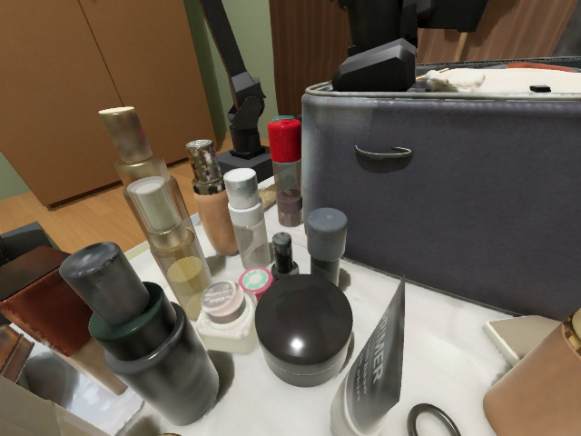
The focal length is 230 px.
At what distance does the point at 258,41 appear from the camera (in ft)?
5.671

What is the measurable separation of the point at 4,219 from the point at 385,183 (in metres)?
1.848

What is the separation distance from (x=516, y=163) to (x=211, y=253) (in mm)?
277

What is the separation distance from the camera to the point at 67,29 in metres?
1.057

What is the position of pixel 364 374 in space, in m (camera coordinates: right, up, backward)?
(0.025, -0.053, -0.078)

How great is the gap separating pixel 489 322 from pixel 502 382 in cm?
5.9

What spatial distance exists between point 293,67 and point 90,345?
1.738 metres

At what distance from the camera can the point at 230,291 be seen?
17.3 cm

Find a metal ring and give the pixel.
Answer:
[448, 424]

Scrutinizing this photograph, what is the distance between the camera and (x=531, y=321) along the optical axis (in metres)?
0.175

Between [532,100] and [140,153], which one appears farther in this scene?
[140,153]

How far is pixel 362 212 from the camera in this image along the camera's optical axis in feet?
0.675

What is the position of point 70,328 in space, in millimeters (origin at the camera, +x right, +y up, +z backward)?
(-116, -58, -121)

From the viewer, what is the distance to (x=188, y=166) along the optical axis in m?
1.660

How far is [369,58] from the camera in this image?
0.561 feet

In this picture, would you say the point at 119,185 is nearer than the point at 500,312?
No

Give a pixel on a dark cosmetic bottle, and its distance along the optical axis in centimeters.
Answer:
(170,342), 10.8 centimeters

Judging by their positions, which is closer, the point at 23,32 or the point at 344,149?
the point at 344,149

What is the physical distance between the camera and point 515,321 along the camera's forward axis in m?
0.176
